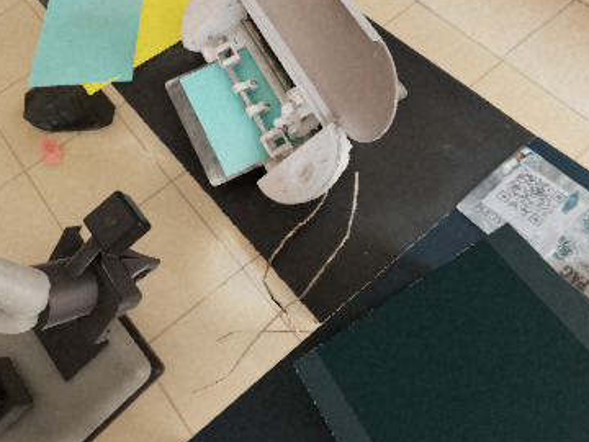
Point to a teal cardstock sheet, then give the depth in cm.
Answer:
(84,46), 70.1 cm

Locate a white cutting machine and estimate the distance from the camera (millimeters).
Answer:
(350, 77), 473 millimeters

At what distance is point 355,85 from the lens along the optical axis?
471mm

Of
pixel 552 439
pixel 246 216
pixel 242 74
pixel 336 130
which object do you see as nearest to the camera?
pixel 552 439

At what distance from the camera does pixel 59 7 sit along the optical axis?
2.403 ft

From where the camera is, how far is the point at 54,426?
984 millimetres

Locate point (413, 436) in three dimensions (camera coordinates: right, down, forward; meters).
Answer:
(0.091, 0.166, 0.319)

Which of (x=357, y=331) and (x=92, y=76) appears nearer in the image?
(x=357, y=331)

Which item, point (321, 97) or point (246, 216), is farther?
point (246, 216)

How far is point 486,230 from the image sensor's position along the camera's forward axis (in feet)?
1.93

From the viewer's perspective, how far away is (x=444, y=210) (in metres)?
0.60

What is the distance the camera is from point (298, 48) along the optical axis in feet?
1.80

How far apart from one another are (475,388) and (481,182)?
0.37 metres

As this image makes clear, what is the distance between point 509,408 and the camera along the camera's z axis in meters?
0.32

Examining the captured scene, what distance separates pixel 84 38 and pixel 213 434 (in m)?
0.75

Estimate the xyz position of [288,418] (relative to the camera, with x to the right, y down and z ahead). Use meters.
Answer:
(-0.010, 0.259, 0.522)

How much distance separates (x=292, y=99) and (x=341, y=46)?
109mm

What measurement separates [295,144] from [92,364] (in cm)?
87.6

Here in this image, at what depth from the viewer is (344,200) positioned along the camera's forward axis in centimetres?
61.0
